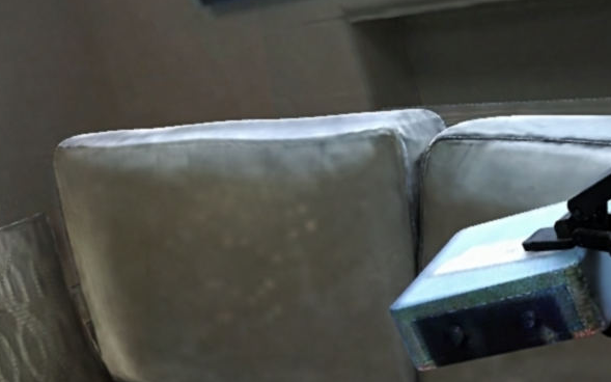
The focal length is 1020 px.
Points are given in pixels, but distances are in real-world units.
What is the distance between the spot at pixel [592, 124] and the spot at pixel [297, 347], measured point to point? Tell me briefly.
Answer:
Straight line: 0.56 m.
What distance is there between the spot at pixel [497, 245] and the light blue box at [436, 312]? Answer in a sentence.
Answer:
That's roughly 0.07 m.
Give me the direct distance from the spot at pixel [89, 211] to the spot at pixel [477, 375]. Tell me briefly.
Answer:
Straight line: 0.90 m.
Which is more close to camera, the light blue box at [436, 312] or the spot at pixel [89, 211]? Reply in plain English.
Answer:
The light blue box at [436, 312], by the look of it.
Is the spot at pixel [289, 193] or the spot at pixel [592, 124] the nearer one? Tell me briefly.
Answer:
Looks like the spot at pixel [592, 124].
